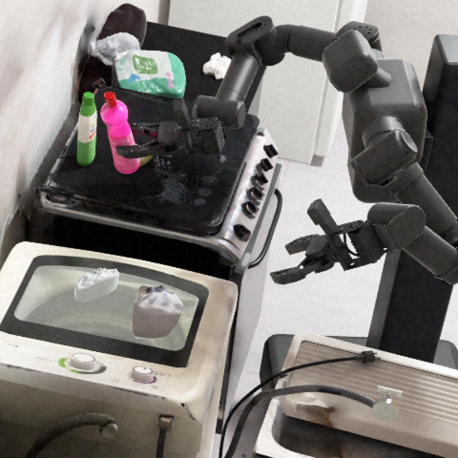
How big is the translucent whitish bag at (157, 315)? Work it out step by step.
Physical size ≈ 12.9 cm
Opposite edges: (157, 286), (157, 338)
Size in the image = 338 - 286 = 52 px
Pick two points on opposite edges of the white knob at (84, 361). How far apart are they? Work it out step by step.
Physical size ≈ 5.7 cm
Opposite edges: (70, 359), (95, 363)
Size in the image = √((95 - 70)² + (363 - 359)²) = 25 px
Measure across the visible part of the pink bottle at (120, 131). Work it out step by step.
Physical size ≈ 6.1 cm
Opposite edges: (108, 135), (130, 129)
Size in the image = √((130 - 108)² + (135 - 129)²) = 23 px
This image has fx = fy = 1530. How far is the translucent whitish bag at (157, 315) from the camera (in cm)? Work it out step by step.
Depth = focal length × physical size / size in the image = 1530 × 12.9 / 52 = 379.6 cm
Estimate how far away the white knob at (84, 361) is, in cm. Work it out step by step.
Depth = focal length × physical size / size in the image = 1530 × 5.7 / 25 = 348.8 cm
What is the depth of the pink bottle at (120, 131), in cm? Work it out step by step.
Depth = focal length × physical size / size in the image = 1530 × 6.1 / 23 = 405.8 cm
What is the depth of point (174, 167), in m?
4.194
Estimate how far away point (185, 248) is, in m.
4.056
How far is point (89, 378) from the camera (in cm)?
343.5
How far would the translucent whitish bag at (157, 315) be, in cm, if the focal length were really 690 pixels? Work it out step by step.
Depth = focal length × physical size / size in the image = 690 × 12.9 / 52 = 171.2 cm
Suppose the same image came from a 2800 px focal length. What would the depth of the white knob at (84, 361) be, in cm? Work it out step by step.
Depth = focal length × physical size / size in the image = 2800 × 5.7 / 25 = 638.4 cm
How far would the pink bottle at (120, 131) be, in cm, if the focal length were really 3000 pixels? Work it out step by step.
Depth = focal length × physical size / size in the image = 3000 × 6.1 / 23 = 795.7 cm
